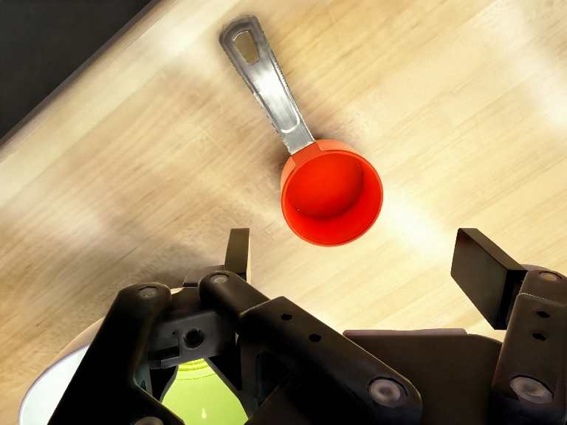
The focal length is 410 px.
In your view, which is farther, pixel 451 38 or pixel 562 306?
pixel 451 38

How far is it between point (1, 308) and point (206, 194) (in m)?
0.154

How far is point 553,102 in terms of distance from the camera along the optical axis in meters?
0.253

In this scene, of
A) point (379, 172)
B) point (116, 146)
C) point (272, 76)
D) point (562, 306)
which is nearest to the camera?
point (562, 306)

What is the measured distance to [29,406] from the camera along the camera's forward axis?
21.6 cm

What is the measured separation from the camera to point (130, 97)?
20.2cm

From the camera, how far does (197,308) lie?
110 mm

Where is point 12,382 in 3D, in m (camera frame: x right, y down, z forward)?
(-0.201, 0.126, 0.307)

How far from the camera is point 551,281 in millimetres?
116

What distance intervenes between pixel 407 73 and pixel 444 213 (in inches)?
4.38

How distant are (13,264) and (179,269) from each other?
0.315 feet

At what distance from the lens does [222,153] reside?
23.0 centimetres

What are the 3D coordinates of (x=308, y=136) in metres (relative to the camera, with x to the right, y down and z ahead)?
(0.012, -0.037, 0.202)

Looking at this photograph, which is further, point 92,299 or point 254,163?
point 92,299

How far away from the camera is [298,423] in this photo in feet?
0.241

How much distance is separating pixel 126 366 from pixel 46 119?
16.3 cm

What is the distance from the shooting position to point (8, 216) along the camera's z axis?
227 millimetres

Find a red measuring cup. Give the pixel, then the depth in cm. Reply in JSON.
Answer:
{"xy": [340, 197], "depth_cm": 24.7}
